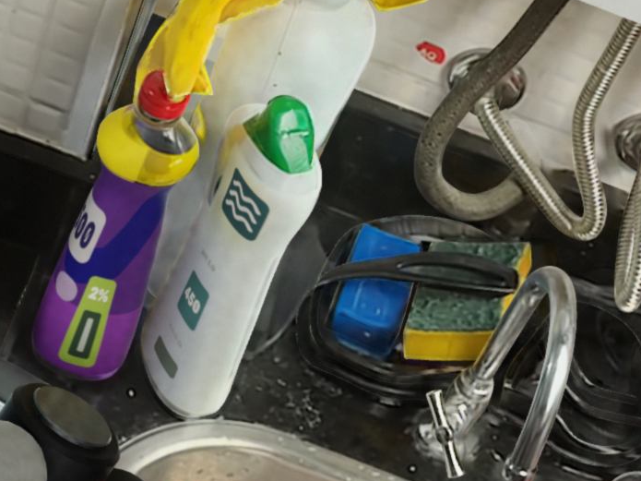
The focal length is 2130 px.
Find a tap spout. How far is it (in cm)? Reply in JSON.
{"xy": [539, 415], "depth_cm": 126.3}
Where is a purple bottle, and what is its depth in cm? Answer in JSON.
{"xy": [136, 164], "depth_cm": 129.5}
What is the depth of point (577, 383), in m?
1.533
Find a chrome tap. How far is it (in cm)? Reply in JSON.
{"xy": [458, 395], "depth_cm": 144.2}
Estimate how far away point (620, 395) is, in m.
1.510
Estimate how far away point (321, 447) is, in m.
1.453
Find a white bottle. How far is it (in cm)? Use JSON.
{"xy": [196, 296], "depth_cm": 137.2}
